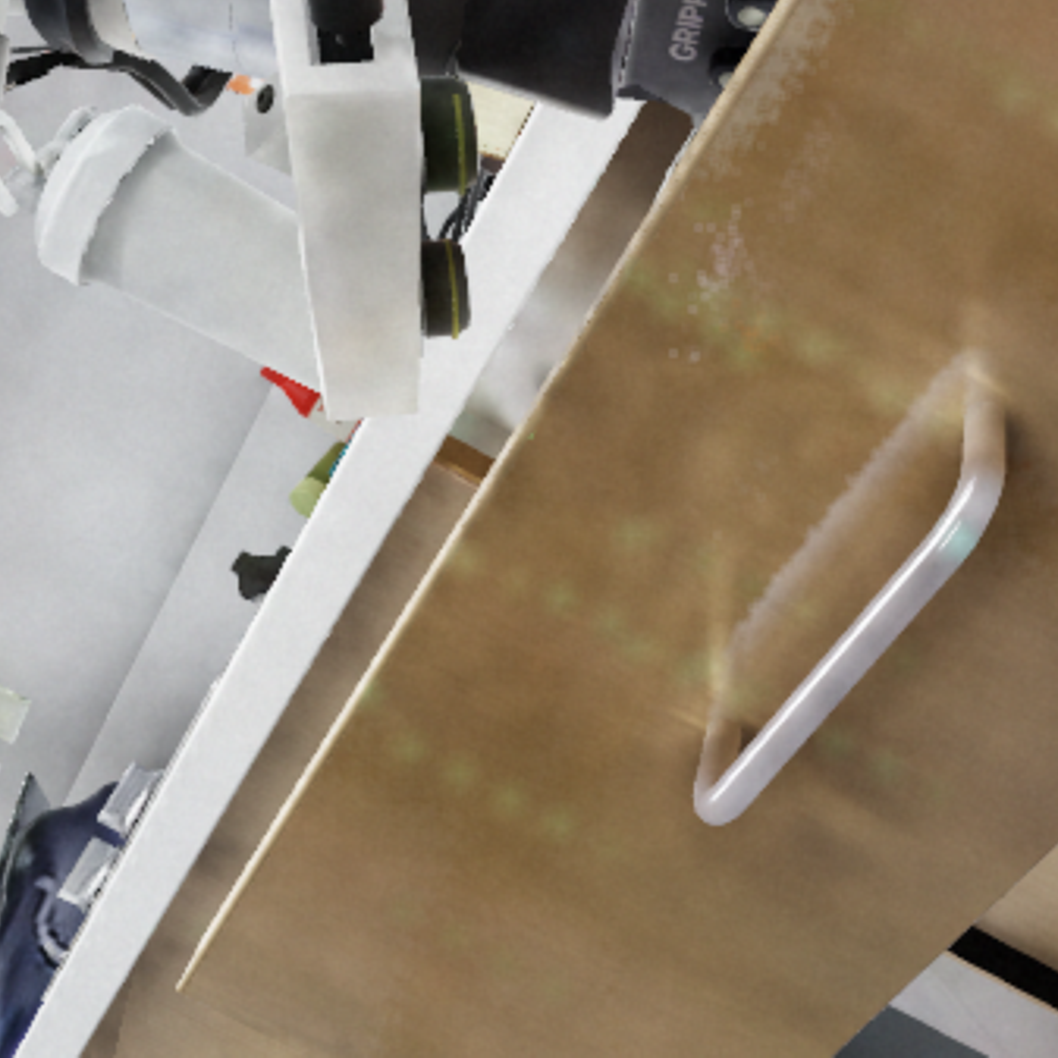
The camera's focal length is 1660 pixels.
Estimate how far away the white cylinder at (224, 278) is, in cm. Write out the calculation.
Real size ≈ 8.0 cm
Endpoints: (199, 332), (264, 194)
Size in the image = √((264 - 199)² + (332 - 194)²) = 153 px
Depth = focal length · real size / size in the image = 1660 · 8.0 / 153 = 86.8 cm
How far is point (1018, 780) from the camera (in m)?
0.364
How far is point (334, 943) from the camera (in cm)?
43.1
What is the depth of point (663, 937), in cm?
40.9
